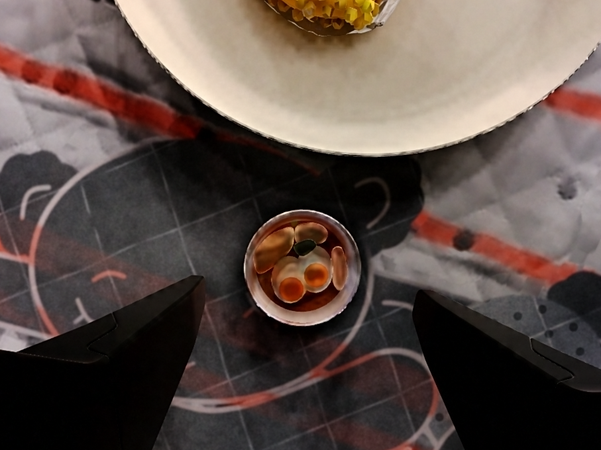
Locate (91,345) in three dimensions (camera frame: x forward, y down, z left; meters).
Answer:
(0.059, 0.021, 0.037)

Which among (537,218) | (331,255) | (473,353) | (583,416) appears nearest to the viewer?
(583,416)

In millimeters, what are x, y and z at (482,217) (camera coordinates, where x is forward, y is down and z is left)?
(153, -3, -78)

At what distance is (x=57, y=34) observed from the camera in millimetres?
145

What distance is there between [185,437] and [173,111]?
0.138 m

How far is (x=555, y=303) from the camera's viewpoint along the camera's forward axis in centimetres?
15.3

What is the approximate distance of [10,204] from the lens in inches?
5.60

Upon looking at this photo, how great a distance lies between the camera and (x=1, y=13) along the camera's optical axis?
144mm

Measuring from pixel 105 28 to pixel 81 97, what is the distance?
0.030 metres

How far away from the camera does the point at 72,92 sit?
0.475 ft

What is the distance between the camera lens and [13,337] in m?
0.141

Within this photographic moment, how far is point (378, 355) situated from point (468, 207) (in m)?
0.074

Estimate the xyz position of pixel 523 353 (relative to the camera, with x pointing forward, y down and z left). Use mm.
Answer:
(71, 26, -44)

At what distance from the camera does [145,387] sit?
70 millimetres

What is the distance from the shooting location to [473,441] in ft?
0.264

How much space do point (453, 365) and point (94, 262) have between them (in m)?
0.138

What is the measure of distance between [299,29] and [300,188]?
6.5cm

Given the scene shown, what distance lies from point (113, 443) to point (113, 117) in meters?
0.128

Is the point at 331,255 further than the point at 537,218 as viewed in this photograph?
No

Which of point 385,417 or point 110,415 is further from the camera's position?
point 385,417

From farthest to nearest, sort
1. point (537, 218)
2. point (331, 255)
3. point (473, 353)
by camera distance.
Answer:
point (537, 218)
point (331, 255)
point (473, 353)

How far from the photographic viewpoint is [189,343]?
0.093 meters
